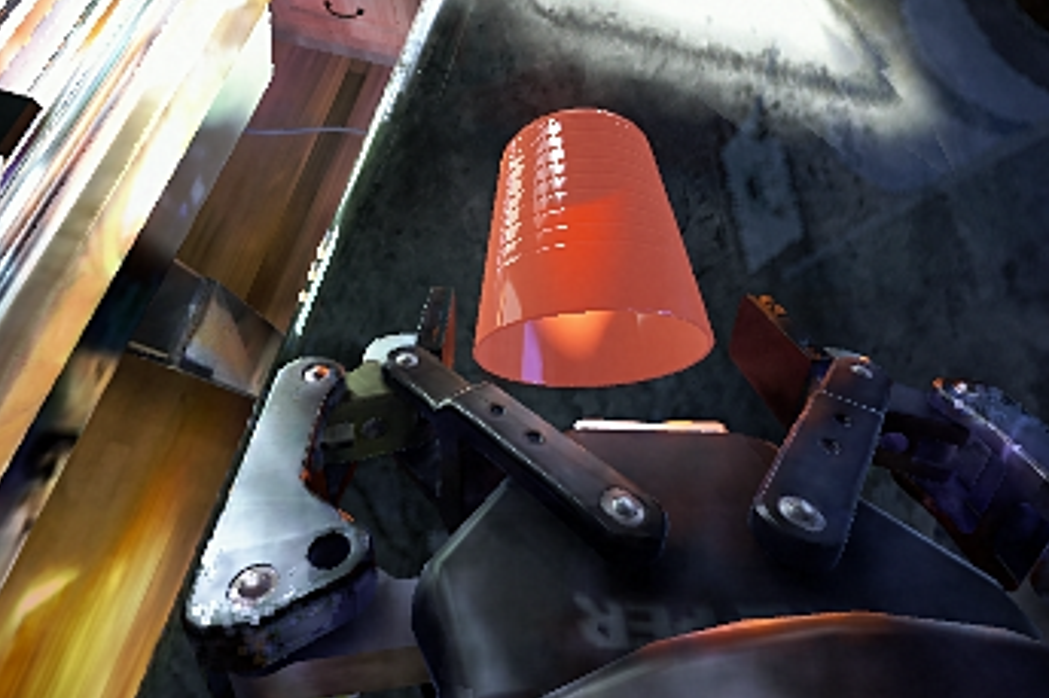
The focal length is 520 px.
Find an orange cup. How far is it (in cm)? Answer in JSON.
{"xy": [571, 251], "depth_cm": 14.7}
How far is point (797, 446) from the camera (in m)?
0.085
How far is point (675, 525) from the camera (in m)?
0.078
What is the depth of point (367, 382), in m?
0.114
